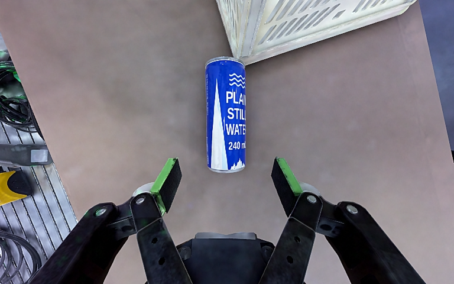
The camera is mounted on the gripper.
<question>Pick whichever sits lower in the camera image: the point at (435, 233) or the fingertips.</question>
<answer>In the camera image, the point at (435, 233) appears lower than the fingertips.</answer>
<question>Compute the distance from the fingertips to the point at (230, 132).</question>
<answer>I estimate 3.4 cm.</answer>
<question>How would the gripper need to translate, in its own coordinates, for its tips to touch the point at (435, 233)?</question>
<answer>Head 33.6 cm to the right, 15.3 cm down and 0.5 cm forward.</answer>
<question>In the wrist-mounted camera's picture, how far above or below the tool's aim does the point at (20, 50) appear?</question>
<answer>The point at (20, 50) is 9.9 cm up.</answer>
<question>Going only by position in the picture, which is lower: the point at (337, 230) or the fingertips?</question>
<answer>In the picture, the point at (337, 230) appears lower than the fingertips.</answer>
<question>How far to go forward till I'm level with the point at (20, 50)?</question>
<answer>The point at (20, 50): 13.3 cm.</answer>
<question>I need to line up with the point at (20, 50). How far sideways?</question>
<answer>Approximately 30.5 cm to the left.</answer>
